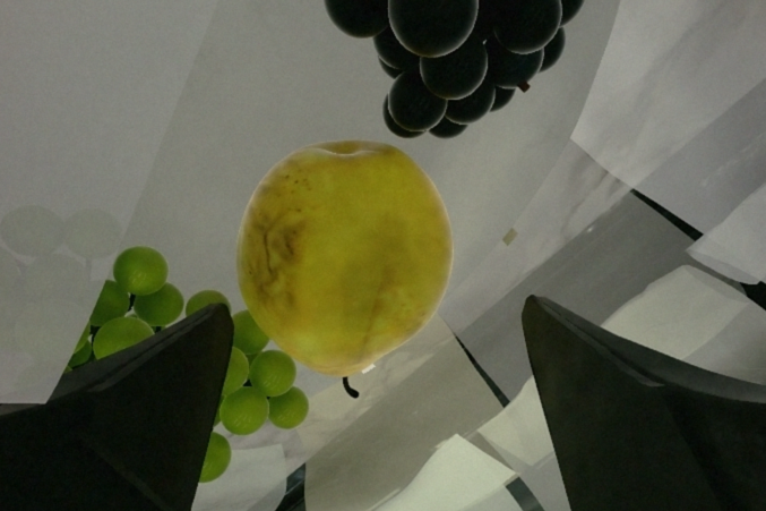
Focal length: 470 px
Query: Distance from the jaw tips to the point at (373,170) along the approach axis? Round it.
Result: 2 cm
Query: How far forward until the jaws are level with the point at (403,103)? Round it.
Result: 3 cm
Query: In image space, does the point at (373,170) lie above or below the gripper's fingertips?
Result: above
